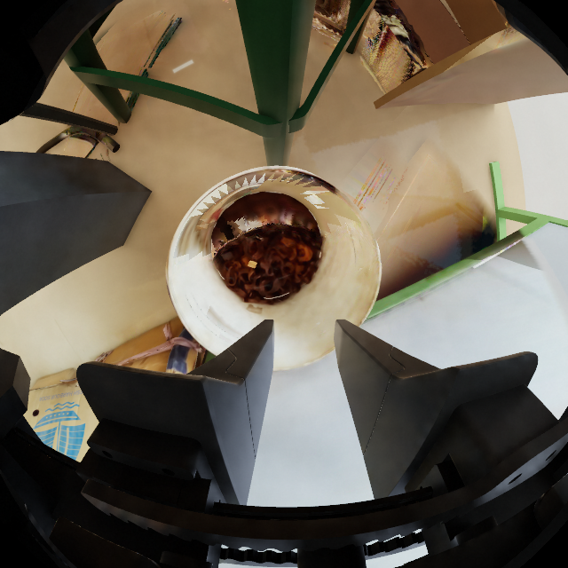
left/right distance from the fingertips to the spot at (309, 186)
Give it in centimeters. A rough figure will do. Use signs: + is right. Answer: 2
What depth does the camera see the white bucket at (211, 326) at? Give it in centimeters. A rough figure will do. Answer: 34
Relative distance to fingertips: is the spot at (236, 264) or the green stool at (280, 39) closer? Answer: green stool at (280, 39)
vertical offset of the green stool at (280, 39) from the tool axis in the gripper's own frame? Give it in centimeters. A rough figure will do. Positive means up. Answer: 17
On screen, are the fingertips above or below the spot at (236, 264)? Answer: below
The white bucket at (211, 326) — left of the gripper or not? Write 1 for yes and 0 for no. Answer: 1
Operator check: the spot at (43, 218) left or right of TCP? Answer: left
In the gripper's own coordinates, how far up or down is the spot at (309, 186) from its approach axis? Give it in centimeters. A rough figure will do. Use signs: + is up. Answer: 7
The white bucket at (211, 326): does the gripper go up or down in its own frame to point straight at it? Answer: down
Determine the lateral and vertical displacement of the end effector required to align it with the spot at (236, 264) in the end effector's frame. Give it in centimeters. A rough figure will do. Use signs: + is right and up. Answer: -10, -6
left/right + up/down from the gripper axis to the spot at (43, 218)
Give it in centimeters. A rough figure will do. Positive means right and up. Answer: -27, 6
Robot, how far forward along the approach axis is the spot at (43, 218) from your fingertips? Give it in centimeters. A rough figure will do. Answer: 9
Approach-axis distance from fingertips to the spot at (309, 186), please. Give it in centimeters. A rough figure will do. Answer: 22
